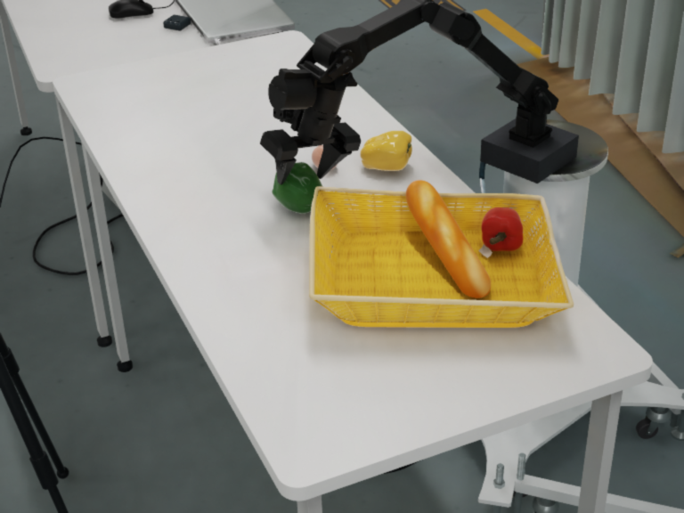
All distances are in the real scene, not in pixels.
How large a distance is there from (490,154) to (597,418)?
70.3cm

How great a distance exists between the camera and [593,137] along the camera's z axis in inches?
95.58

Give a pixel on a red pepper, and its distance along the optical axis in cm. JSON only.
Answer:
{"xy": [501, 225], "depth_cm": 189.6}

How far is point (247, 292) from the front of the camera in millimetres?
1885

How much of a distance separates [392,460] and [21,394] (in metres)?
1.107

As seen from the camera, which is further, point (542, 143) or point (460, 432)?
point (542, 143)

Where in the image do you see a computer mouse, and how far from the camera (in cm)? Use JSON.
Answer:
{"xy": [116, 7], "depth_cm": 288.1}

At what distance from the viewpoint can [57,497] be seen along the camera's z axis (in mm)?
2076

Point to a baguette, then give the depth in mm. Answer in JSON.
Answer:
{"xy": [473, 272], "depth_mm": 1834}

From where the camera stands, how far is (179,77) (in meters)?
2.561

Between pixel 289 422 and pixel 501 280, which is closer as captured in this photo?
pixel 289 422

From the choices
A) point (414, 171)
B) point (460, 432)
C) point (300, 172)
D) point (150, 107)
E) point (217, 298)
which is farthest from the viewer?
point (150, 107)

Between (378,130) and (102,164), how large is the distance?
55.4 cm

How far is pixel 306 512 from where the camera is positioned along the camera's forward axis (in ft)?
5.249

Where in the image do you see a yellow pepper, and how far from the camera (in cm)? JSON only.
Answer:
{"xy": [375, 150], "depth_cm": 215.4}

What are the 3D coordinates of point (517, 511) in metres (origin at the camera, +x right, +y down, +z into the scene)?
(0.383, 0.559, 2.525)

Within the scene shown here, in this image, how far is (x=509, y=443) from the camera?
257.9 centimetres

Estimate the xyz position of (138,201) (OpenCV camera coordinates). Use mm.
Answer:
(-376, -101, 2128)

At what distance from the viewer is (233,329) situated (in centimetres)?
180.3

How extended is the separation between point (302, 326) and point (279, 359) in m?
0.087

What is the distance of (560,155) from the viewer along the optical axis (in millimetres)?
2302
